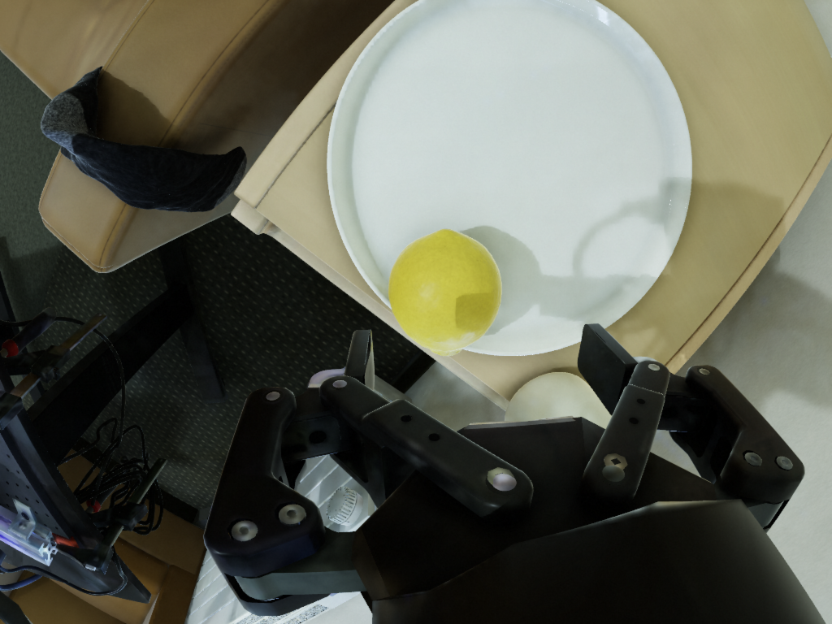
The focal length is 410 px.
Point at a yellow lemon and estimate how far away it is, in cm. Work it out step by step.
Location: (439, 272)
Edge pixels: (403, 248), (486, 331)
Size in pixels = √((486 − 403)² + (331 − 248)²) = 117 px
True size ≈ 6.7 cm
Distance = focal length × true size / size in pixels = 410 × 6.7 / 117 = 23.5 cm
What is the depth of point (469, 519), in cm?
7.1
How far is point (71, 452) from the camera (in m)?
1.05
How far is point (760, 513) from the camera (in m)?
0.07
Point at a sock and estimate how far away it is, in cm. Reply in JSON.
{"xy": [68, 115], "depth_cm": 18.9}
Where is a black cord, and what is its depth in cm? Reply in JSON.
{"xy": [108, 592], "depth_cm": 39.9}
